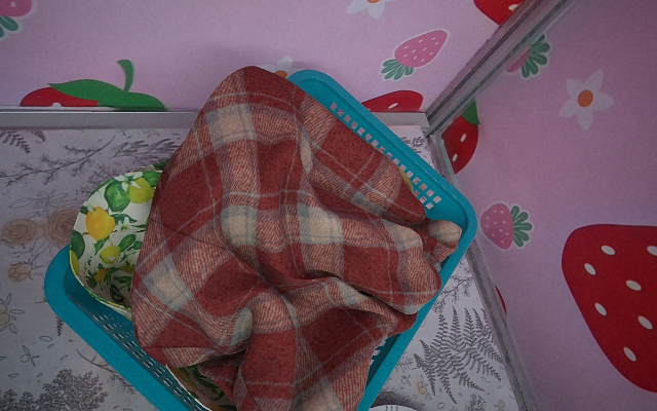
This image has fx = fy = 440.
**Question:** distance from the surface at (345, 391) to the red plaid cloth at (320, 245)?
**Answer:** 116 mm.

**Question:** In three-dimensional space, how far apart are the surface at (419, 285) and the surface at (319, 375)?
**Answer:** 118 mm.

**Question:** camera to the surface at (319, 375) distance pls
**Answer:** 334 mm.

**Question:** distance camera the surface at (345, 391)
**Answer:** 317 mm.

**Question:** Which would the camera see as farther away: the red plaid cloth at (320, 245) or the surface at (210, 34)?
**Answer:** The surface at (210, 34).

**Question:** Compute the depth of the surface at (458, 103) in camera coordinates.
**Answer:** 653 mm.

